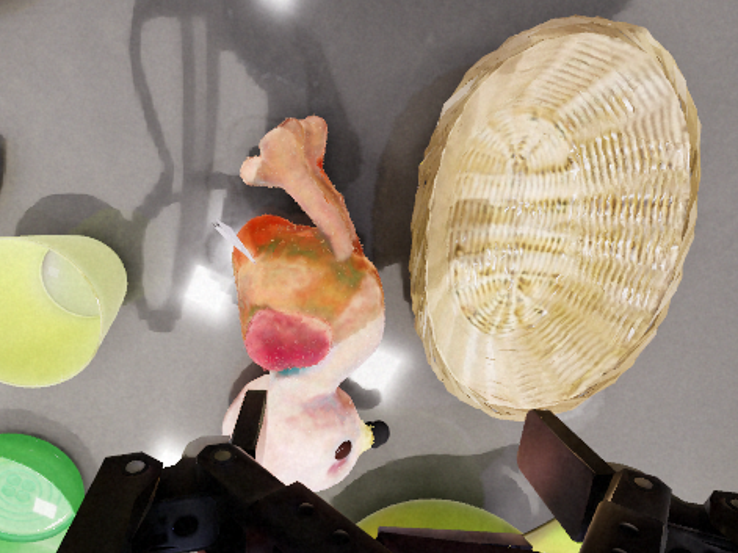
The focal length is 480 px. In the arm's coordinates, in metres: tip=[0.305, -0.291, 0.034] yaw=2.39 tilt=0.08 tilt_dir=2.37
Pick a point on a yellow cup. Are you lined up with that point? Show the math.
Yellow cup: pixel (16, 290)
Spot straight below the gripper: (345, 320)
Offset right in the picture ≈ -0.193 m
Offset up in the picture ≈ -0.003 m
Picture right, in the arm's axes = (cos(yaw), sin(yaw)) = (cos(2.39), sin(2.39)) = (-0.731, 0.683)
Picture up, in the arm's axes = (-sin(yaw), cos(yaw)) = (-0.683, -0.731)
Move = offset right * picture right + offset up * picture up = -0.193 * (-0.731, 0.683) + (-0.003) * (-0.683, -0.731) = (0.143, -0.130) m
Target = tip + move = (0.305, -0.291) + (0.143, -0.130) = (0.448, -0.421) m
Length of the move = sqrt(0.143^2 + (-0.130)^2) = 0.193 m
Lined up (within 0.02 m)? 0.193 >= 0.02, so no
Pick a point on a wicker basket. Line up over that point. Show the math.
Wicker basket: pixel (514, 281)
Spot straight below the gripper: (345, 320)
Offset right in the picture ≈ 0.126 m
Offset up in the picture ≈ 0.015 m
Picture right, in the arm's axes = (cos(yaw), sin(yaw)) = (cos(2.39), sin(2.39)) = (-0.731, 0.683)
Picture up, in the arm's axes = (-sin(yaw), cos(yaw)) = (-0.683, -0.731)
Move = offset right * picture right + offset up * picture up = 0.126 * (-0.731, 0.683) + 0.015 * (-0.683, -0.731) = (-0.102, 0.075) m
Target = tip + move = (0.305, -0.291) + (-0.102, 0.075) = (0.203, -0.216) m
Length of the move = sqrt((-0.102)^2 + 0.075^2) = 0.127 m
Already lined up (within 0.02 m)? 0.127 >= 0.02, so no
